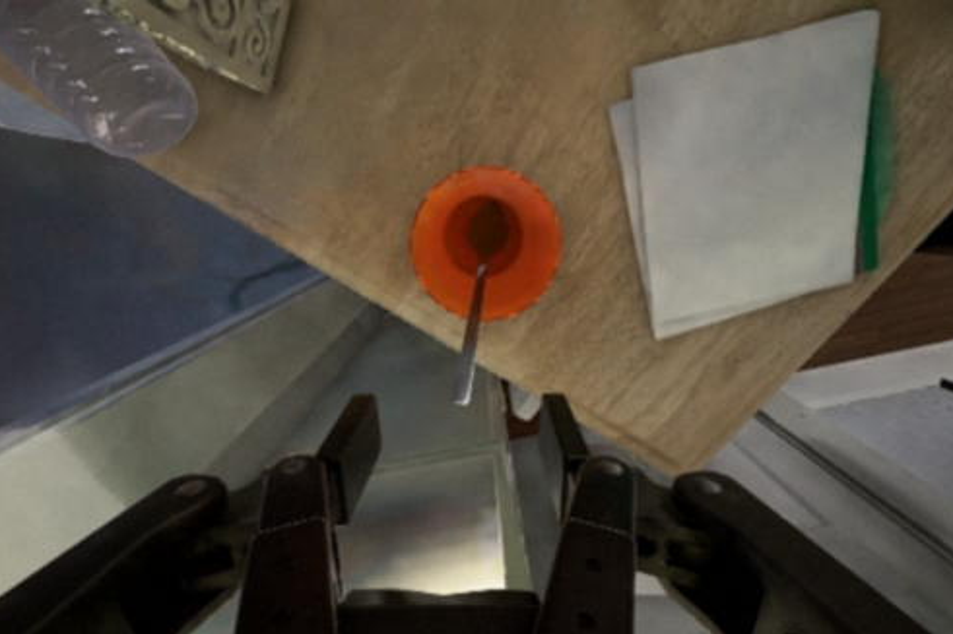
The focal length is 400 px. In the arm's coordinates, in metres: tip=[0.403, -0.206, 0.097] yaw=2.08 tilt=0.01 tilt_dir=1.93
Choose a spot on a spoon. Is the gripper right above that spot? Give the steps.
Spoon: at (490, 237)
Where the gripper would land: (465, 349)
Error right in the image ≈ 0.014 m
Error up in the image ≈ 0.050 m
Image right, in the arm's axes = (cos(yaw), sin(yaw)) = (cos(2.08), sin(2.08)) = (-0.487, 0.873)
Image up, in the arm's axes = (-sin(yaw), cos(yaw)) = (-0.873, -0.487)
Move = error right · image right + error up · image up = 0.014 · (-0.487, 0.873) + 0.050 · (-0.873, -0.487) = (-0.050, -0.012) m
New position = tip + move = (0.403, -0.206) + (-0.050, -0.012) = (0.353, -0.218) m
Distance to move = √((-0.050)² + (-0.012)²) = 0.051 m
Lined up (within 0.02 m)? 0.051 ≥ 0.02, so no
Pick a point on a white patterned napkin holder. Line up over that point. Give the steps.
White patterned napkin holder: at (235, 26)
Where the gripper would land: (465, 349)
Error right in the image ≈ -0.117 m
Error up in the image ≈ 0.154 m
Image right, in the arm's axes = (cos(yaw), sin(yaw)) = (cos(2.08), sin(2.08)) = (-0.487, 0.873)
Image up, in the arm's axes = (-sin(yaw), cos(yaw)) = (-0.873, -0.487)
Move = error right · image right + error up · image up = -0.117 · (-0.487, 0.873) + 0.154 · (-0.873, -0.487) = (-0.077, -0.177) m
New position = tip + move = (0.403, -0.206) + (-0.077, -0.177) = (0.326, -0.383) m
Distance to move = √((-0.077)² + (-0.177)²) = 0.193 m
Already lined up (within 0.02 m)? 0.193 ≥ 0.02, so no
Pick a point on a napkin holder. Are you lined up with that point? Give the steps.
Napkin holder: at (181, 16)
Where the gripper would land: (465, 349)
Error right in the image ≈ -0.124 m
Error up in the image ≈ 0.147 m
Image right, in the arm's axes = (cos(yaw), sin(yaw)) = (cos(2.08), sin(2.08)) = (-0.487, 0.873)
Image up, in the arm's axes = (-sin(yaw), cos(yaw)) = (-0.873, -0.487)
Move = error right · image right + error up · image up = -0.124 · (-0.487, 0.873) + 0.147 · (-0.873, -0.487) = (-0.068, -0.180) m
New position = tip + move = (0.403, -0.206) + (-0.068, -0.180) = (0.335, -0.386) m
Distance to move = √((-0.068)² + (-0.180)²) = 0.192 m
Lined up (within 0.02 m)? 0.192 ≥ 0.02, so no
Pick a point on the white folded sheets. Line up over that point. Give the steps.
White folded sheets: at (769, 194)
Where the gripper would land: (465, 349)
Error right in the image ≈ 0.205 m
Error up in the image ≈ 0.077 m
Image right, in the arm's axes = (cos(yaw), sin(yaw)) = (cos(2.08), sin(2.08)) = (-0.487, 0.873)
Image up, in the arm's axes = (-sin(yaw), cos(yaw)) = (-0.873, -0.487)
Move = error right · image right + error up · image up = 0.205 · (-0.487, 0.873) + 0.077 · (-0.873, -0.487) = (-0.167, 0.141) m
New position = tip + move = (0.403, -0.206) + (-0.167, 0.141) = (0.236, -0.065) m
Distance to move = √((-0.167)² + 0.141²) = 0.219 m
Already lined up (within 0.02 m)? 0.219 ≥ 0.02, so no
